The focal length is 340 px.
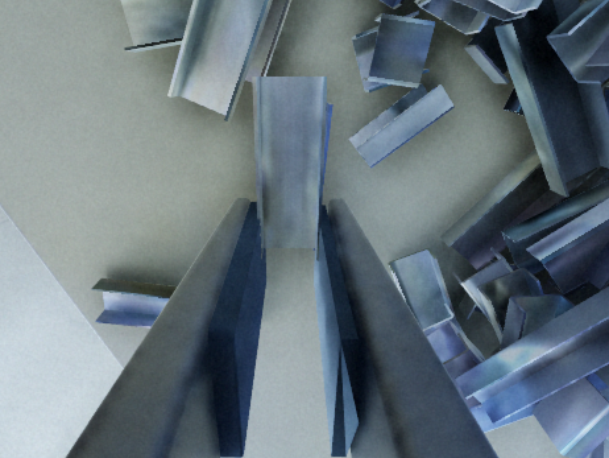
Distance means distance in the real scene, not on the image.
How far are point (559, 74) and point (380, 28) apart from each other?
0.142 ft

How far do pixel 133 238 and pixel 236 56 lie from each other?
0.062 metres

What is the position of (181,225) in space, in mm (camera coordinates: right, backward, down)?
(-37, -98, -1)

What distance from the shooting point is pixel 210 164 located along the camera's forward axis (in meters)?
0.091

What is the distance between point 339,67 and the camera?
0.268ft

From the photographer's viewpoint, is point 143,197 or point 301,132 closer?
point 301,132

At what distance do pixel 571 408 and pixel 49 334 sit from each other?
1347 millimetres

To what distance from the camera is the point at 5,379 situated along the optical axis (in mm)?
1142

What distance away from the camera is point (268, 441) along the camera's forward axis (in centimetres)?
13.9

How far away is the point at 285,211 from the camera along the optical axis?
72 mm

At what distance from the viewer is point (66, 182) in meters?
0.092

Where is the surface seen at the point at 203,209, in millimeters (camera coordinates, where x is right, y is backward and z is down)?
(-29, -96, -6)

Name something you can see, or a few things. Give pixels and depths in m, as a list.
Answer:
- metal strip (278, 106): 0.063 m

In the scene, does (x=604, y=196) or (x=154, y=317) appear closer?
(x=604, y=196)

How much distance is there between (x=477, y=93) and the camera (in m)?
0.085

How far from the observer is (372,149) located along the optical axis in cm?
7.7

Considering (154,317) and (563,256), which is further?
(154,317)

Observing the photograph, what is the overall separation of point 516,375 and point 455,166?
5.5cm
